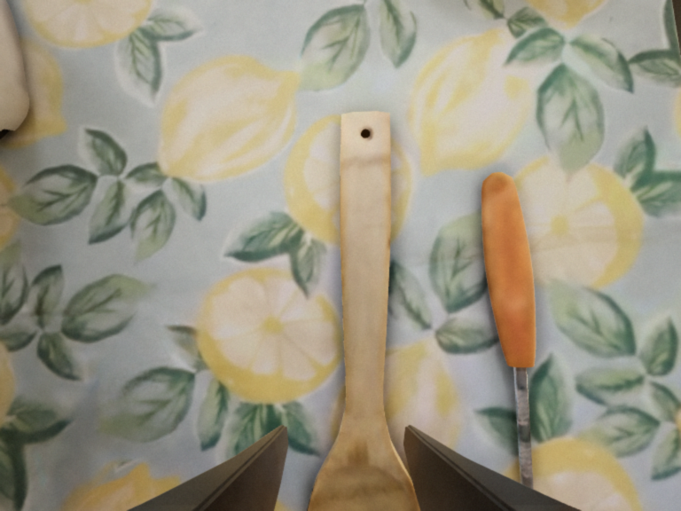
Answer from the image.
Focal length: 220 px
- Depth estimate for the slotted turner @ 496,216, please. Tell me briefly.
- Looks like 0.116 m.
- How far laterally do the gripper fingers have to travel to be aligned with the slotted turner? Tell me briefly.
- 0.078 m right.
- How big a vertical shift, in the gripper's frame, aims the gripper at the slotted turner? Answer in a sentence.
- Offset is 0.087 m up.
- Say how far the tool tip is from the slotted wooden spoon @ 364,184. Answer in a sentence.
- The slotted wooden spoon is 0.116 m away.
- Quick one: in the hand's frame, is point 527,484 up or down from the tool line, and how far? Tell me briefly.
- 0.042 m down in the tool frame.
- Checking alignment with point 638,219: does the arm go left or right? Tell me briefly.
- Going by the photo, right.
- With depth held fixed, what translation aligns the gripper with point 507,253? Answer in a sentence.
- Slide 0.082 m right and 0.070 m up.
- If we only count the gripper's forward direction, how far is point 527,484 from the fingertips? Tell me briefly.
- Around 0.005 m to go.
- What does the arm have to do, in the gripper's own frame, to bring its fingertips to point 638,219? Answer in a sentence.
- It's 0.161 m right, 0.085 m up and 0.053 m forward in the gripper's frame.
